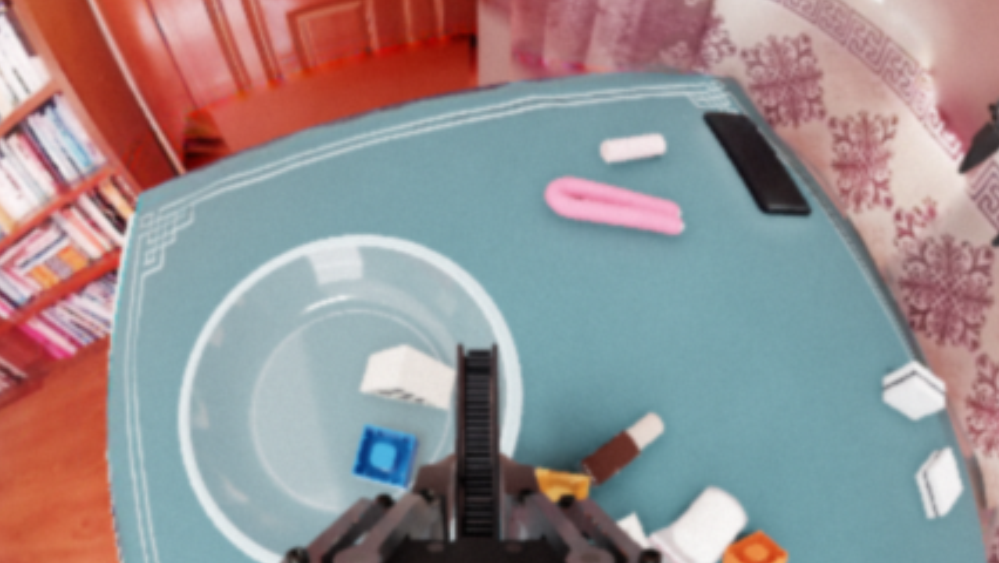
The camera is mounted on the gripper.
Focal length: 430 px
What translation, sideways and vertical only, points the jaws at the orange building block at 749,561?
[A] left: 17.3 centimeters, up: 8.8 centimeters [B] right: 17.3 centimeters, up: 8.8 centimeters [C] right: 17.3 centimeters, down: 8.8 centimeters [D] left: 17.3 centimeters, down: 8.8 centimeters
[C]
What translation, sideways and vertical only, points the jaws at the white sponge at 915,390?
[A] left: 39.0 centimeters, up: 0.5 centimeters [B] right: 39.0 centimeters, up: 0.5 centimeters
[B]
What translation, sideways and vertical only, points the jaws at the gauze roll at 723,517?
[A] left: 14.7 centimeters, up: 5.4 centimeters [B] right: 14.7 centimeters, up: 5.4 centimeters [C] left: 14.7 centimeters, down: 5.4 centimeters [D] right: 14.7 centimeters, down: 5.4 centimeters
[D]
What translation, sideways and vertical only, points the jaws at the triangle block at 418,385?
[A] right: 3.7 centimeters, up: 1.8 centimeters [B] left: 3.7 centimeters, up: 1.8 centimeters
[B]
What translation, sideways and vertical only, points the jaws at the pink foam hair curler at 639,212?
[A] left: 13.4 centimeters, down: 14.5 centimeters [B] left: 13.4 centimeters, up: 14.5 centimeters [C] right: 13.4 centimeters, up: 14.5 centimeters [D] right: 13.4 centimeters, down: 14.5 centimeters
[C]
Robot self-check: advance 2 centimeters in gripper direction; still short of the white sponge at 915,390?
[A] No [B] Yes
[B]
